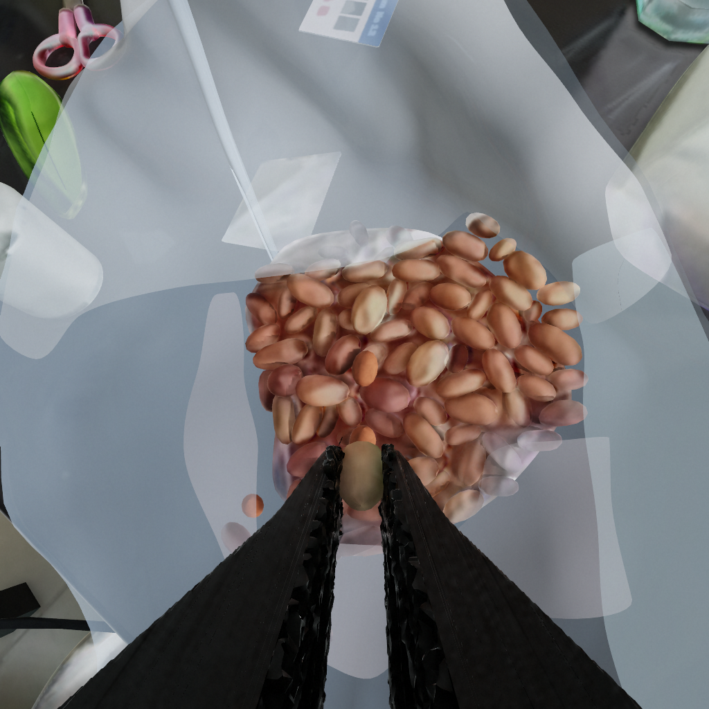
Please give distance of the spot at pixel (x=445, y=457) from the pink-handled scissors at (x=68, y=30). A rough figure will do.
It's about 13 inches.
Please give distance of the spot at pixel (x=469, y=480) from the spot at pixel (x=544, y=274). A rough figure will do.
It's about 3 inches.
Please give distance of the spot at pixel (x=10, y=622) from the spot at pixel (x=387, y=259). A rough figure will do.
It's about 12 inches.
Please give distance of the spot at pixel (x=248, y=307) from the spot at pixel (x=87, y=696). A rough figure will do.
It's about 5 inches.
